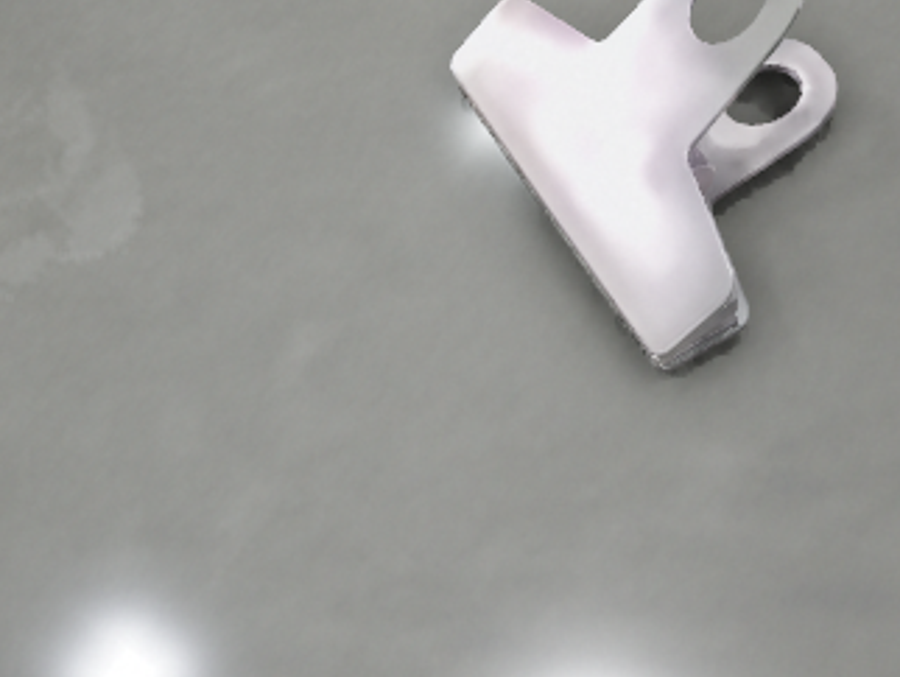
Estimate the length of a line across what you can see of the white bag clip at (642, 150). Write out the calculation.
Actual span ≈ 6.7 cm
Edge pixels: (548, 216), (799, 42)
Apparent span = sqrt((799 - 548)^2 + (216 - 42)^2) = 305 px
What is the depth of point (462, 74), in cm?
27.0
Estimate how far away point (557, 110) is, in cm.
25.2
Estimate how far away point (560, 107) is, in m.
0.252
